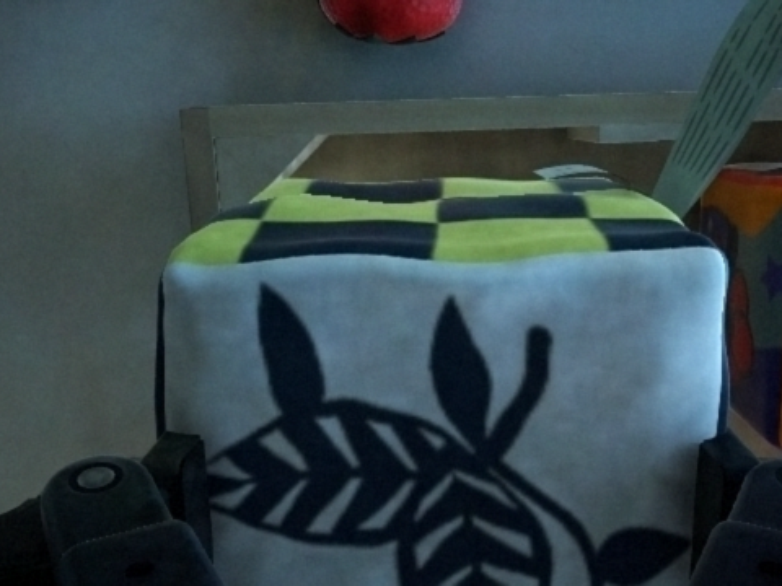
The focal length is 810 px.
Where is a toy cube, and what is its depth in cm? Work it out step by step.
Pixel: (478, 308)
Endpoints: (158, 293), (726, 293)
Size in the image = 726 - 158 = 568 px
True size: about 7.4 cm
Depth = focal length * true size / size in the image = 810 * 7.4 / 568 = 10.6 cm
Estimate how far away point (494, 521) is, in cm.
11.3
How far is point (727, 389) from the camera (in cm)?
11.1
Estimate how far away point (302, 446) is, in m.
0.11
